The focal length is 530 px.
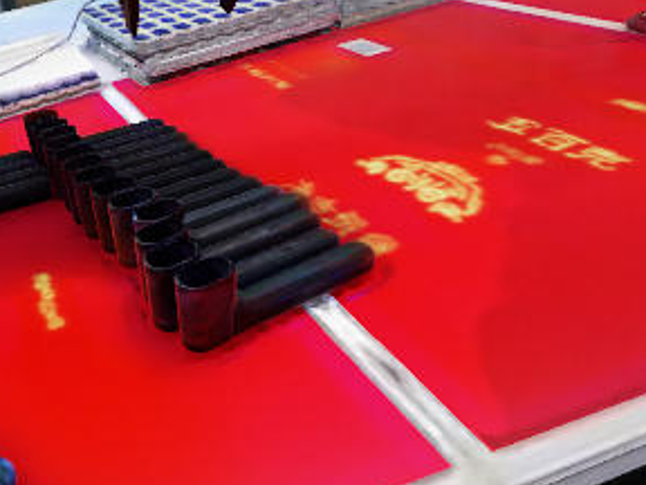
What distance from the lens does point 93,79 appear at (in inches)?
24.89

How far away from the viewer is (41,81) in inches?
23.54

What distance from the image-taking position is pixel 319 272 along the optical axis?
13.14 inches

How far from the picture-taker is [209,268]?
28.9cm

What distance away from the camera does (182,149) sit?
46.8 cm

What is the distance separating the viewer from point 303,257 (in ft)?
1.147

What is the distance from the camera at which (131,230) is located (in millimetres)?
332

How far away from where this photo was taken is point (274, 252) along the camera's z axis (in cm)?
34.7

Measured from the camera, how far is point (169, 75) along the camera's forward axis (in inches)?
26.21
